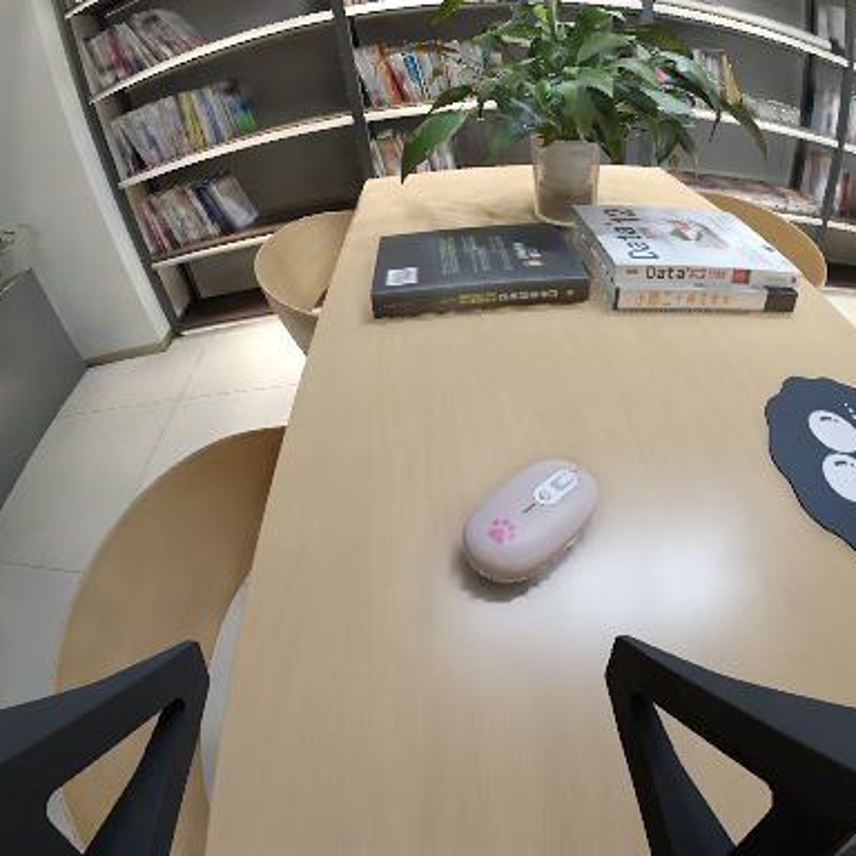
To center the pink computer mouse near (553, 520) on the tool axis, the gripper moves 3.6 in to the right and 1.8 in down.
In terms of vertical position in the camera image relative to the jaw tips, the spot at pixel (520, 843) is further down.
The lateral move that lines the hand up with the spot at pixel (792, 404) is 14.4 in to the right.
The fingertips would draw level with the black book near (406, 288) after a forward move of 17.0 in.
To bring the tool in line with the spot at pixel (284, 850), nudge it left.
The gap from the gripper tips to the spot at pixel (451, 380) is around 13.4 in.
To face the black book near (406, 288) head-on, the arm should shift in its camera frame up.
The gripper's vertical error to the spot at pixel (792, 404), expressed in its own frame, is 0.7 in up.
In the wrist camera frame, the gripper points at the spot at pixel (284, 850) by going down.
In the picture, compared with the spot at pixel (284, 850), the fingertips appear higher.
